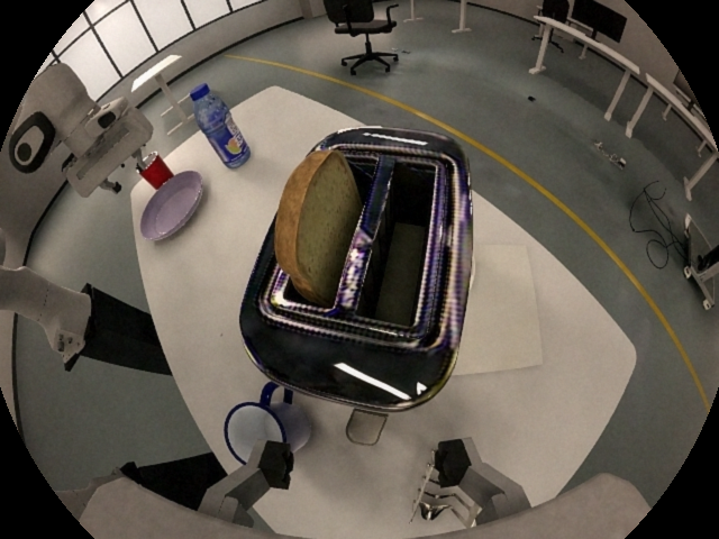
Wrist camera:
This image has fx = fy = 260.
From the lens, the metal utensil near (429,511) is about 0.215 m away.
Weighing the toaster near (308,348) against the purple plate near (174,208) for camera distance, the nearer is the toaster.
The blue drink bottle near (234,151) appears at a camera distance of 0.480 m.
